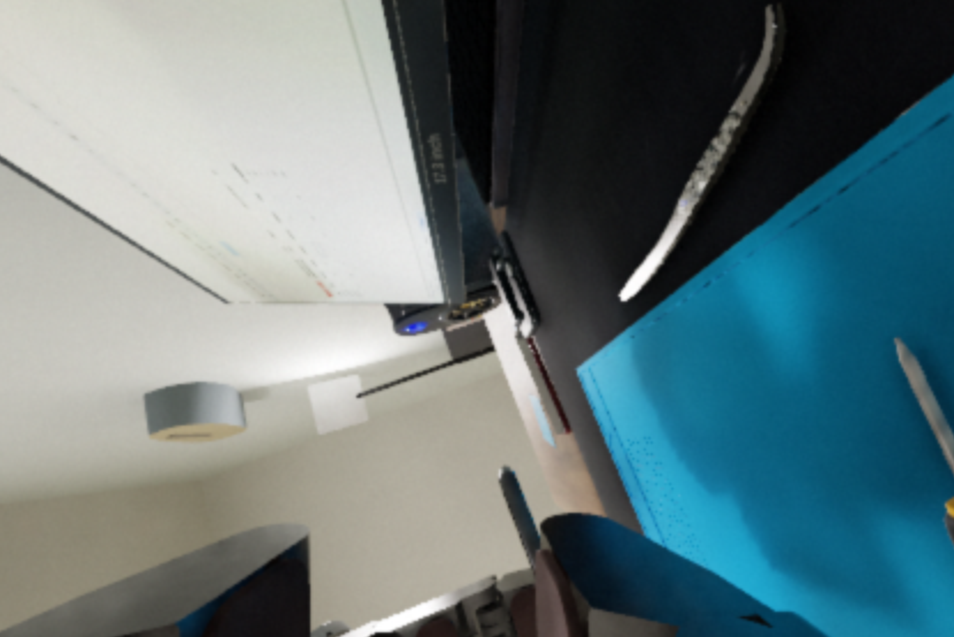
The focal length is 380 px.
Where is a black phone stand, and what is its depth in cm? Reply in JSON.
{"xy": [513, 302], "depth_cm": 44.2}
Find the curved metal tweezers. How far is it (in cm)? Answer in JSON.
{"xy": [695, 201], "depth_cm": 13.9}
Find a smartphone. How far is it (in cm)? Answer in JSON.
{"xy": [557, 412], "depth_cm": 48.6}
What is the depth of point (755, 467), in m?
0.16
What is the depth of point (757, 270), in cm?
12.8
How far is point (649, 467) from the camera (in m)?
0.27
